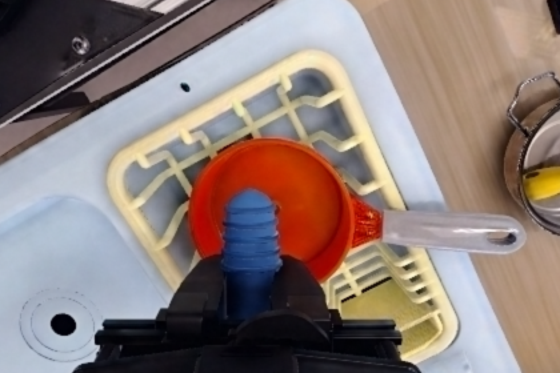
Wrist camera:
Q: my fingertips and the yellow dish rack at (351, 105): how far apart?
A. 67.7 centimetres
B. 9.7 centimetres
C. 18.5 centimetres
D. 35.4 centimetres
A: B
Q: Along the hand's up/down axis, how far is the knife from the gripper's pointing line?
A: 1.7 centimetres up
Q: From the camera, how far is the knife?
A. 29.4 centimetres
B. 101.0 centimetres
C. 54.5 centimetres
A: A
Q: Is the knife located on the left relative to the gripper in this image?
A. Yes
B. No
A: B
